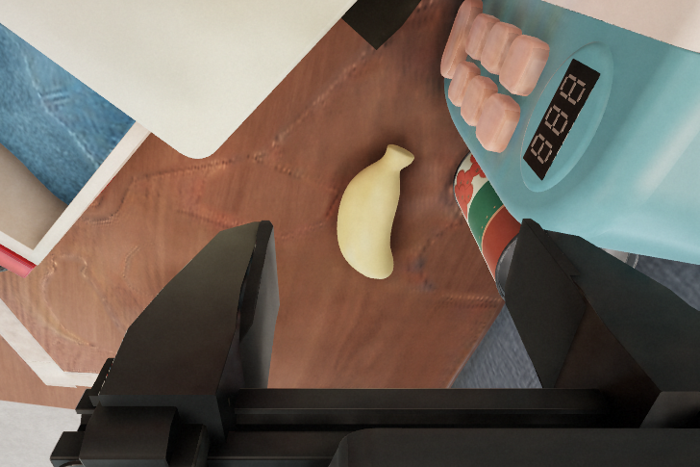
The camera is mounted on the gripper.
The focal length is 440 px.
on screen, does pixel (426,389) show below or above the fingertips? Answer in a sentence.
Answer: In the photo, pixel (426,389) is below the fingertips.
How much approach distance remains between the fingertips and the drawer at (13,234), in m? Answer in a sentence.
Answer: The forward distance from the fingertips along the gripper's axis to the drawer at (13,234) is 0.080 m.
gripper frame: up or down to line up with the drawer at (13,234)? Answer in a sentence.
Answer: To aim directly at the drawer at (13,234), the end effector must shift, in its own frame, down.
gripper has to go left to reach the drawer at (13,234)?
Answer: Yes.
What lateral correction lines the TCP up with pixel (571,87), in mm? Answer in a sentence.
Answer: Measured sideways from the fingers, the position of pixel (571,87) is 52 mm to the right.
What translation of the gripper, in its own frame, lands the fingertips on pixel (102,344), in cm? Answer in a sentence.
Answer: The TCP reaches pixel (102,344) after a tool-frame translation of 19.6 cm to the left, 21.9 cm down and 16.4 cm forward.
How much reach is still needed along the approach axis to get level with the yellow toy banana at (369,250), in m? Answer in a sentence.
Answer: Along the tool axis, the yellow toy banana at (369,250) sits beyond the tool tip by 0.136 m.
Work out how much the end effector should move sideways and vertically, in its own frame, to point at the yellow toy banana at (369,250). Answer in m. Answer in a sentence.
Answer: To line the gripper up with the yellow toy banana at (369,250) in its own frame, it should move 0.010 m to the right and 0.103 m down.
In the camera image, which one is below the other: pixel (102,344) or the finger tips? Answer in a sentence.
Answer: Pixel (102,344) appears below the finger tips in the camera image.
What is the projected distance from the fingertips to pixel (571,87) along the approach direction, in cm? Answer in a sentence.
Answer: Only counting the approach direction, pixel (571,87) is forward of the fingertip plane by 4.2 cm.
